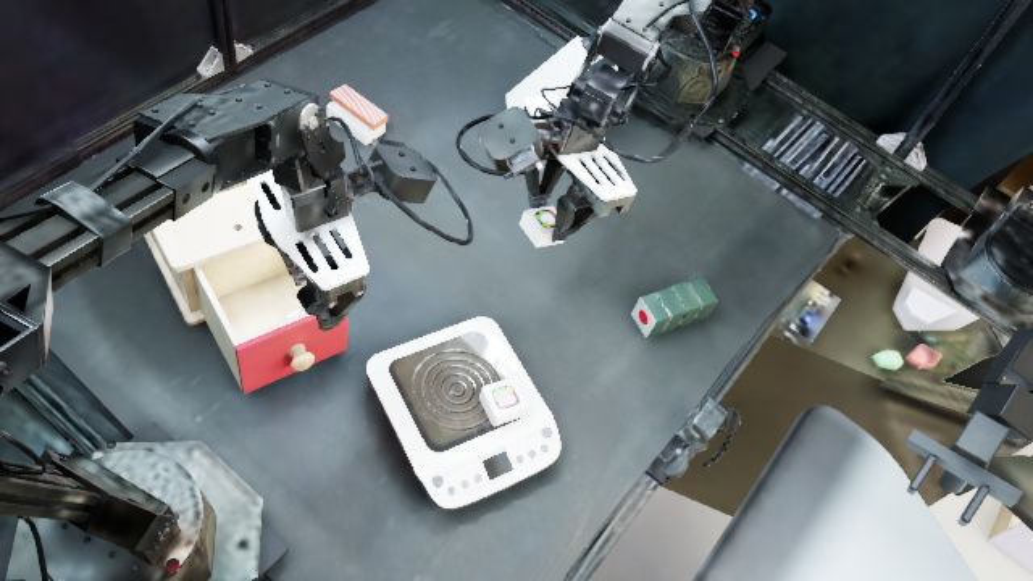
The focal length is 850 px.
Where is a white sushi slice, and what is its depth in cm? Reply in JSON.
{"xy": [539, 233], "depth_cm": 88.8}
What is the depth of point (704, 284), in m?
1.016
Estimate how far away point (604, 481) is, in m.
0.890
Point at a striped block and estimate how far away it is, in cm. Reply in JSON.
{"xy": [342, 99], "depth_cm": 108.9}
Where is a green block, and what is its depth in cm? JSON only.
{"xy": [651, 323], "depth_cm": 98.2}
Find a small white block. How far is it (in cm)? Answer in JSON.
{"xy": [504, 397], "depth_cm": 86.2}
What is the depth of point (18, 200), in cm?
95.5
